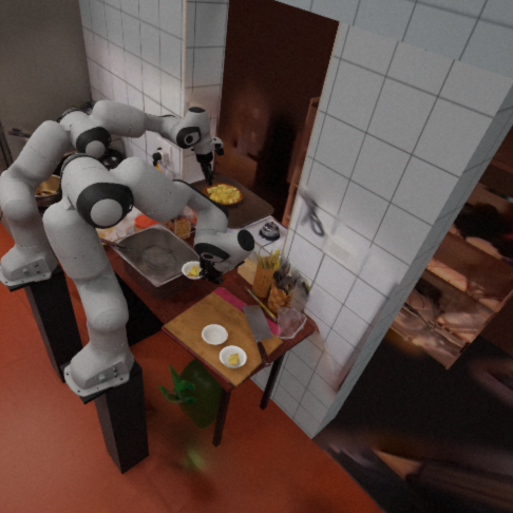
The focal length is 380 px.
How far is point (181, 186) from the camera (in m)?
1.011
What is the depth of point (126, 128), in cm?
136.2
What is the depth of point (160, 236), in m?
1.704
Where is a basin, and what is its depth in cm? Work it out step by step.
Pixel: (173, 248)
Endpoints: (130, 277), (186, 242)
Size in the image = √((186 - 130)² + (277 - 242)²) = 66 px
Real size ≈ 27.6 cm
Depth = focal length · real size / size in the image = 380 · 27.6 / 66 = 158.9 cm
